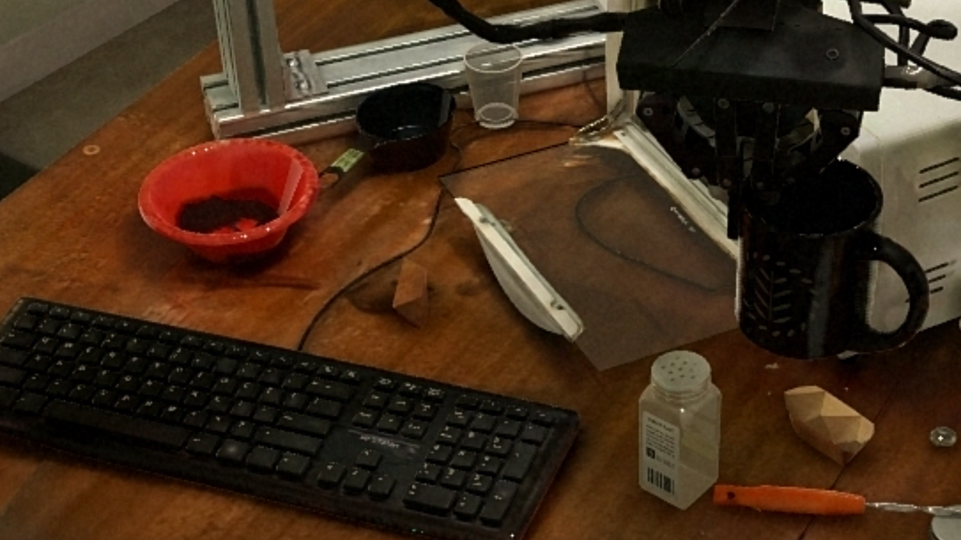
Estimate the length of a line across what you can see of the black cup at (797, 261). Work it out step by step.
Physical span ~ 10.3 cm
Edge pixels: (738, 269), (905, 249)
Span in pixels = sqrt((905 - 738)**2 + (269 - 249)**2) = 168 px
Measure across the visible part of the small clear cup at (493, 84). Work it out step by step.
Physical span ~ 4.5 cm
Edge pixels: (468, 84), (520, 84)
Span in pixels = 520 - 468 = 52 px
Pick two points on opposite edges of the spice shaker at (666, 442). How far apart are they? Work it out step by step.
Physical span ~ 5.5 cm
Edge pixels: (638, 442), (718, 442)
Span in pixels = 718 - 638 = 80 px
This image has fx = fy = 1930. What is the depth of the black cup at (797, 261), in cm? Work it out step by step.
Distance = focal length * physical span / span in pixels = 1930 * 10.3 / 168 = 118.3 cm
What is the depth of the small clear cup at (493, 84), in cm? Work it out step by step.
Distance = focal length * physical span / span in pixels = 1930 * 4.5 / 52 = 167.0 cm
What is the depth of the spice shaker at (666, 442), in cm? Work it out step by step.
Distance = focal length * physical span / span in pixels = 1930 * 5.5 / 80 = 132.7 cm
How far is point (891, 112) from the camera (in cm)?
133.4
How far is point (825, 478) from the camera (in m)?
1.35
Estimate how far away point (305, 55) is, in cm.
171.5
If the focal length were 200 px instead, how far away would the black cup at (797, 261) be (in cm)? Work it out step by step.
Distance = focal length * physical span / span in pixels = 200 * 10.3 / 168 = 12.3 cm
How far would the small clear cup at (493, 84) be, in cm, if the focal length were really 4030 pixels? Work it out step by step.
Distance = focal length * physical span / span in pixels = 4030 * 4.5 / 52 = 348.8 cm
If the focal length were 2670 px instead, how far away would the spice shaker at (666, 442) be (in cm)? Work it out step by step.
Distance = focal length * physical span / span in pixels = 2670 * 5.5 / 80 = 183.6 cm
